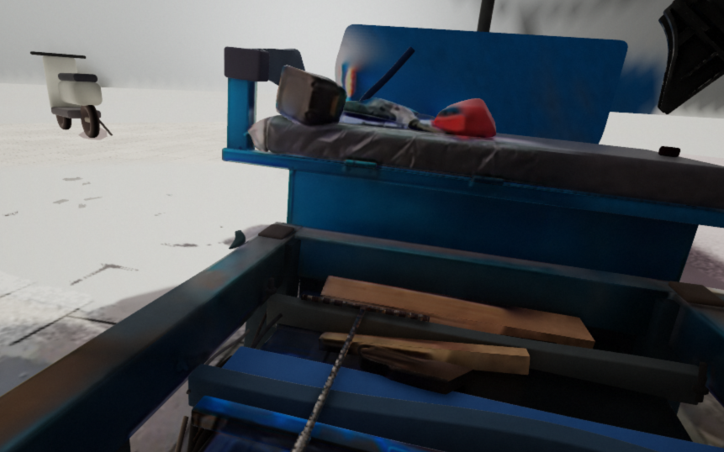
- distant one of the spot at 223,436, the grey rectangular slab at pixel 295,139: the grey rectangular slab at pixel 295,139
- camera range to the spot at 402,118: 0.830 meters
- the spot at 668,209 depth estimate: 0.665 meters
- the spot at 221,435 z distance from camera: 0.399 meters
- extra camera distance the spot at 516,189 compared to the spot at 465,417: 0.310 meters
- Euclidean distance the spot at 668,209 to the grey rectangular slab at pixel 295,139: 0.586 meters
